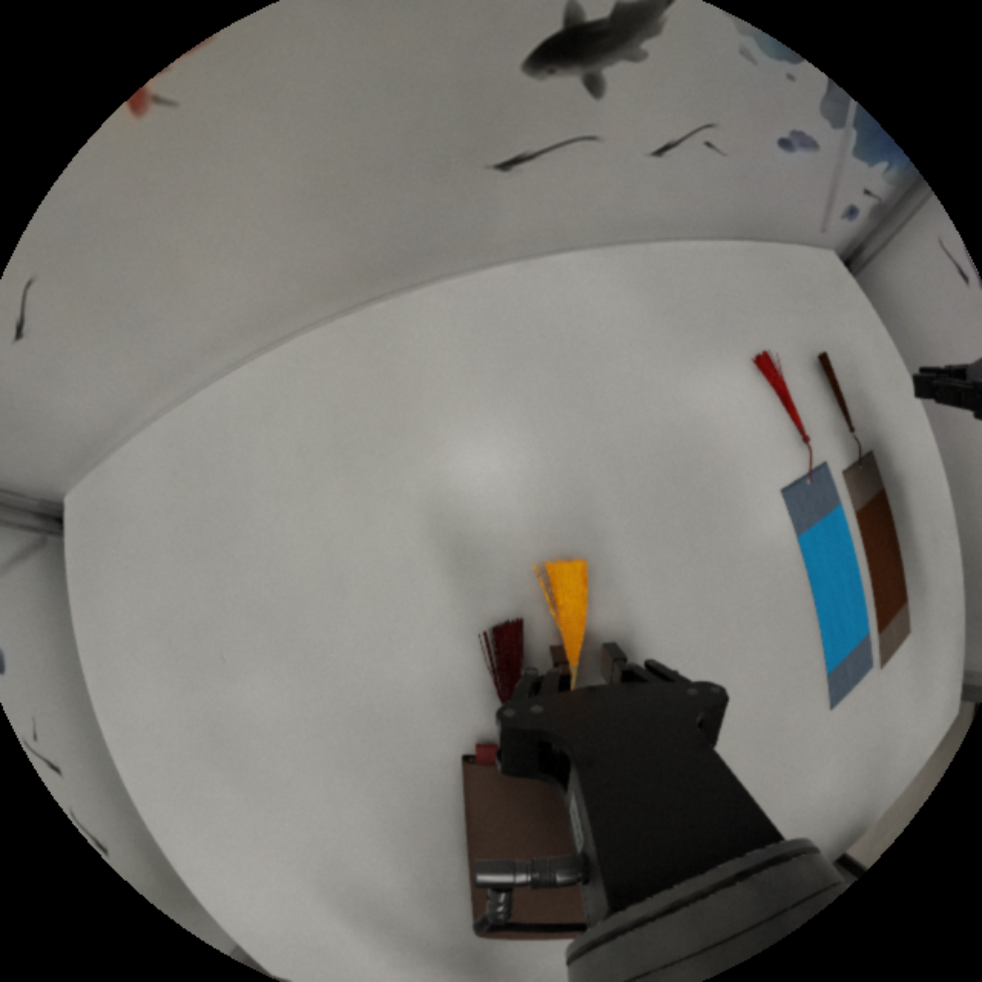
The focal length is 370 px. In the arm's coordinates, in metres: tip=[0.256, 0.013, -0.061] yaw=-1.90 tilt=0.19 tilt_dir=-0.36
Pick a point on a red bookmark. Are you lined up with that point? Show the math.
Red bookmark: at (507, 646)
Going straight down, the gripper lands at: (573, 649)
Offset right in the image ≈ -0.040 m
Offset up in the image ≈ 0.002 m
Image right, in the arm's axes = (cos(yaw), sin(yaw)) = (cos(-1.90), sin(-1.90)) = (-0.323, -0.946)
Image up, in the arm's axes = (-sin(yaw), cos(yaw)) = (0.946, -0.323)
Move = offset right × image right + offset up × image up = -0.040 × (-0.323, -0.946) + 0.002 × (0.946, -0.323) = (0.015, 0.037) m
Target = tip + move = (0.256, 0.013) + (0.015, 0.037) = (0.271, 0.050) m
Distance to move = √(0.015² + 0.037²) = 0.040 m
Lined up (within 0.02 m)? 0.040 ≥ 0.02, so no
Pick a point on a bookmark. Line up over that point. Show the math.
Bookmark: at (826, 528)
Going straight down, the gripper lands at: (573, 649)
Offset right in the image ≈ 0.223 m
Offset up in the image ≈ 0.064 m
Image right, in the arm's axes = (cos(yaw), sin(yaw)) = (cos(-1.90), sin(-1.90)) = (-0.323, -0.946)
Image up, in the arm's axes = (-sin(yaw), cos(yaw)) = (0.946, -0.323)
Move = offset right × image right + offset up × image up = 0.223 × (-0.323, -0.946) + 0.064 × (0.946, -0.323) = (-0.011, -0.232) m
Target = tip + move = (0.256, 0.013) + (-0.011, -0.232) = (0.245, -0.219) m
Distance to move = √((-0.011)² + (-0.232)²) = 0.232 m
Lined up already (within 0.02 m)? 0.232 ≥ 0.02, so no
